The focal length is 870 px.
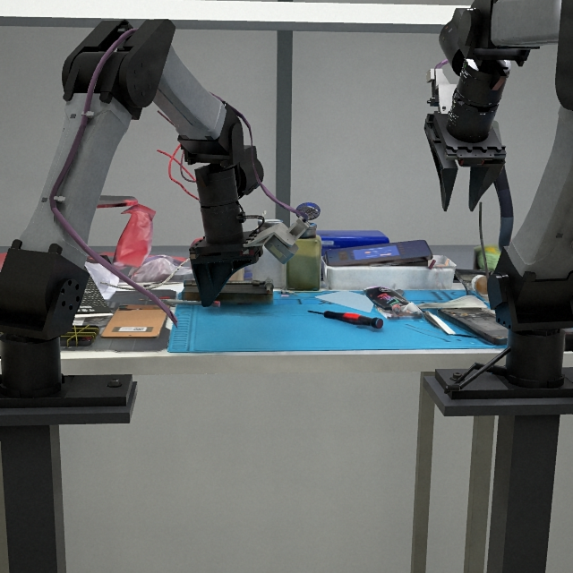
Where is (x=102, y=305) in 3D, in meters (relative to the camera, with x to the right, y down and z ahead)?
(-0.274, 0.029, 1.291)

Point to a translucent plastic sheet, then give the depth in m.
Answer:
(355, 298), 1.393 m

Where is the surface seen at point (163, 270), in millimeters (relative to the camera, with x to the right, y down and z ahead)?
(-216, -27, 1519)

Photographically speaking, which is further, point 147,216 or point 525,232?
point 147,216

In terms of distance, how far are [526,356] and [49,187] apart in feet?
1.826

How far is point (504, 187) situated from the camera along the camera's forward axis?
126.5cm

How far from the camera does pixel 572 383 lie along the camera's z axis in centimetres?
97.8

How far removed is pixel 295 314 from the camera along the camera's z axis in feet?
4.269

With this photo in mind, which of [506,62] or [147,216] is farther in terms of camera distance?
[147,216]

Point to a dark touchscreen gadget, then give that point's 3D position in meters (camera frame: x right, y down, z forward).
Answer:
(400,256), at (0.193, -0.051, 1.465)

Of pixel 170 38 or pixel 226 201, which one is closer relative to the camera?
pixel 170 38

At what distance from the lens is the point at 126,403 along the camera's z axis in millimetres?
922

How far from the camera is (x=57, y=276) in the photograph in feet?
2.991

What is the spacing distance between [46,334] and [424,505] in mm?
1319

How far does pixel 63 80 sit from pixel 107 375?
1.128 ft

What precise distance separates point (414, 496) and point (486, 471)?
0.496 meters

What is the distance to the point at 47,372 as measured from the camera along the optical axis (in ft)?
3.010

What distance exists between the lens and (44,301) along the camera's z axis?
2.946 feet

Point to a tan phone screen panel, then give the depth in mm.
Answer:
[138, 325], 1221 mm

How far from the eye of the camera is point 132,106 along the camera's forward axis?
0.992m

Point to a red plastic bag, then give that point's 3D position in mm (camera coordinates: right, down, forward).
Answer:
(132, 240), at (-268, -80, 1511)
